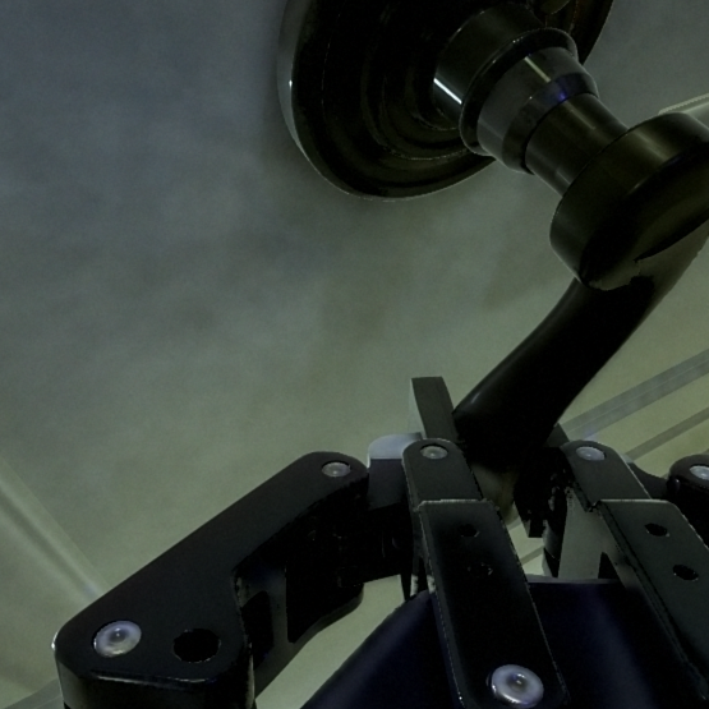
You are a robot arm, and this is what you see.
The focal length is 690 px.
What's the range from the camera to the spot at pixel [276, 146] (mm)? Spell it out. One hundred twenty millimetres.
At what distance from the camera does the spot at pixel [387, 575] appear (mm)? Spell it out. One hundred twenty-four millimetres.
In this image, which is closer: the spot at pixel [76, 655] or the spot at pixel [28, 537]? The spot at pixel [76, 655].
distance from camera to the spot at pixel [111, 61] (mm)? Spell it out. Ninety-four millimetres.
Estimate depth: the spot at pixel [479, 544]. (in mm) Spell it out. Ninety-four millimetres.
